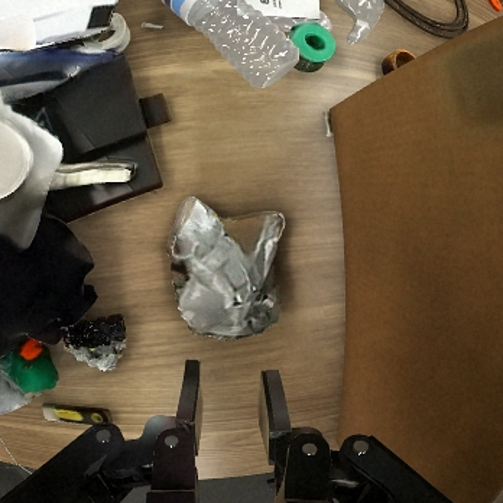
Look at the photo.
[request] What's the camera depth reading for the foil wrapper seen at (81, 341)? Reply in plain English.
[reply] Relative to the camera, the foil wrapper seen at (81, 341) sits at a depth of 276 mm.
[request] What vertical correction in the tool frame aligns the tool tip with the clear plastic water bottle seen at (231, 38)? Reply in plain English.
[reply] The up/down move of the end effector in its own frame that lines it up with the clear plastic water bottle seen at (231, 38) is 208 mm up.
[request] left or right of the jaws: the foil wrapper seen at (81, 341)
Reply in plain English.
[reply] From the hand's current position, the foil wrapper seen at (81, 341) is to the left.
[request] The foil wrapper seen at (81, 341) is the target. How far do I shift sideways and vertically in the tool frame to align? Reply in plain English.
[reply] The in-plane displacement from the gripper axis to the foil wrapper seen at (81, 341) amounts to 158 mm left and 74 mm down.
